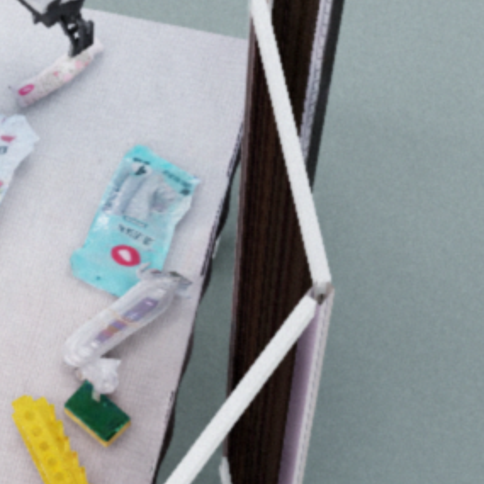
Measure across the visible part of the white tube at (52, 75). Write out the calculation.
True span ~ 16.2 cm
Endpoints: (16, 98), (93, 51)
Span in pixels = sqrt((93 - 16)**2 + (98 - 51)**2) = 90 px
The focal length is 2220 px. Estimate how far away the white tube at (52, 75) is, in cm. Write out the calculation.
Depth = focal length * true span / span in pixels = 2220 * 16.2 / 90 = 399.6 cm
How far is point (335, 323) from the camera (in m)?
4.44
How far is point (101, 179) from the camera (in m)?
3.87
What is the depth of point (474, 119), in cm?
464.9
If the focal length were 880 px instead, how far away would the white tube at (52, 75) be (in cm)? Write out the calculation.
Depth = focal length * true span / span in pixels = 880 * 16.2 / 90 = 158.4 cm
